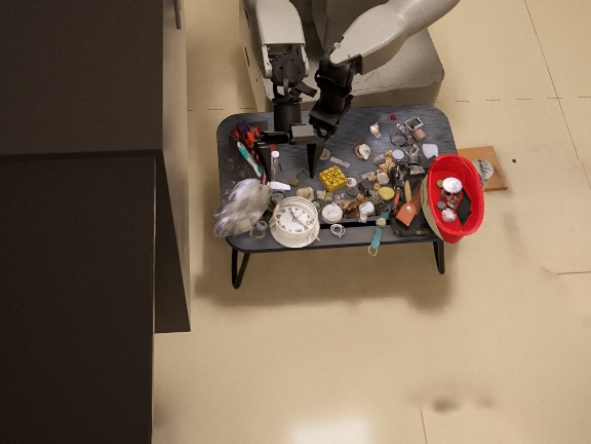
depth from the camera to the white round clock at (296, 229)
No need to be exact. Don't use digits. one hundred seventy-six centimetres
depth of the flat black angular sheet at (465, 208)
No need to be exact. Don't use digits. one hundred eighty-four centimetres
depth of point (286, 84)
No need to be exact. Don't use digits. one hundred fifty-two centimetres
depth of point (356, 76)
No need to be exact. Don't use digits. two hundred nine centimetres
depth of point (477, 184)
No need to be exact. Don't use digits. one hundred eighty-two centimetres
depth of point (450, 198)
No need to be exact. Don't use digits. one hundred eighty-four centimetres
